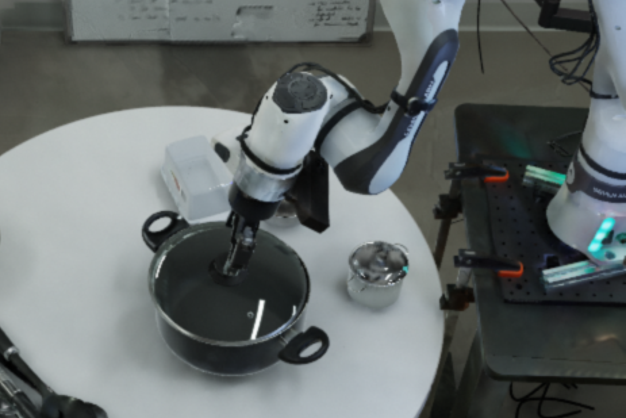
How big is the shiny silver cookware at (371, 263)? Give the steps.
Real span ≈ 8.9 cm
Edge pixels: (351, 263), (406, 263)
Span in the image = 406 - 351 = 55 px
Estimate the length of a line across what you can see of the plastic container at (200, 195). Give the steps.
Real span ≈ 15.1 cm
Edge pixels: (179, 140), (216, 214)
Span in the image = √((216 - 179)² + (214 - 140)²) = 83 px
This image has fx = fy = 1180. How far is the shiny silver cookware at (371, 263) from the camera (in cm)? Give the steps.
Depth = focal length · real span / span in the image = 1180 · 8.9 / 55 = 190.9 cm
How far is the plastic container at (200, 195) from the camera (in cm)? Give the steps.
Depth = focal length · real span / span in the image = 1180 · 15.1 / 83 = 214.7 cm
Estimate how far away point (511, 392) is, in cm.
268.9
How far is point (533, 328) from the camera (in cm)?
180.2
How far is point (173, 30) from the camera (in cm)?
348.1
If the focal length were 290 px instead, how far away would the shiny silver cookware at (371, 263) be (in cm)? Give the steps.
Depth = focal length · real span / span in the image = 290 · 8.9 / 55 = 46.9 cm
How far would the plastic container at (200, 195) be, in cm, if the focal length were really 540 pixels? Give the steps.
Depth = focal length · real span / span in the image = 540 · 15.1 / 83 = 98.2 cm
